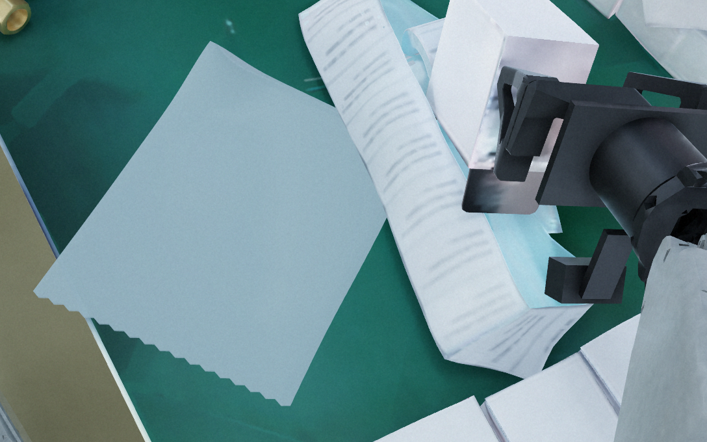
Q1. From this vantage point, how far off is the spot at (x=650, y=326)? Report lengths in mm. Answer in JSON.
A1. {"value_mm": 407}

Q2. In three-dimensional space, how far apart are the flat grey sheet at pixel (x=227, y=211) and the spot at (x=485, y=340)? Report lengths in mm. Answer in JSON.
A2. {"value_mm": 222}

Q3. Is the spot at (x=523, y=91) located more distant from the camera compared to the spot at (x=451, y=69)? Answer in JSON.
A3. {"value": false}

Q4. What's the as-the-crow-flies distance from the spot at (x=563, y=333) to the spot at (x=650, y=326)? Report lengths in mm. Answer in JSON.
A4. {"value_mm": 299}

Q5. Distance of the flat grey sheet at pixel (x=227, y=211) from the lens? Report lengths in mm. Answer in JSON.
A5. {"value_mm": 747}

